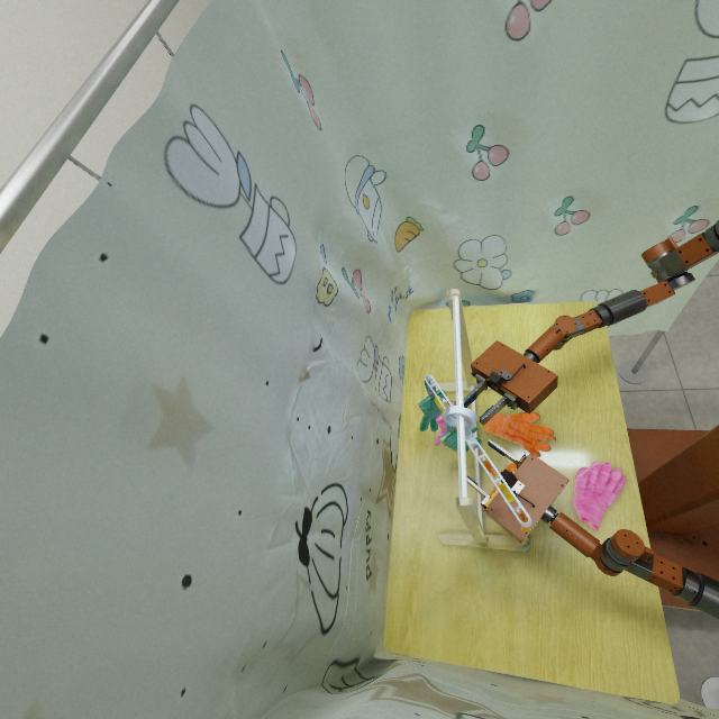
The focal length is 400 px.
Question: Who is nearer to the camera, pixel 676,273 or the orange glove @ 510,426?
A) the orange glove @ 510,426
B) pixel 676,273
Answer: B) pixel 676,273

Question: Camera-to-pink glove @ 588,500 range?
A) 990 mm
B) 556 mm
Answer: A) 990 mm

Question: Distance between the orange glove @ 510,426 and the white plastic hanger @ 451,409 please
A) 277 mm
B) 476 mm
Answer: B) 476 mm

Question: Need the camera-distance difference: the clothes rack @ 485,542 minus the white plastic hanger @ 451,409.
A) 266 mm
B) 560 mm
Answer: A) 266 mm

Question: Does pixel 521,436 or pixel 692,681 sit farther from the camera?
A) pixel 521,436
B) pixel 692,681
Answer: B) pixel 692,681

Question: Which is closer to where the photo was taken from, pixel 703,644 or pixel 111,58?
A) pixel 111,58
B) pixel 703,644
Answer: A) pixel 111,58

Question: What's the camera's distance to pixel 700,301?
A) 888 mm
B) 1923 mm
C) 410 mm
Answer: B) 1923 mm

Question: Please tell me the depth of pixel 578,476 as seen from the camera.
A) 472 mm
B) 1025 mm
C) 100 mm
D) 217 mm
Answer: B) 1025 mm

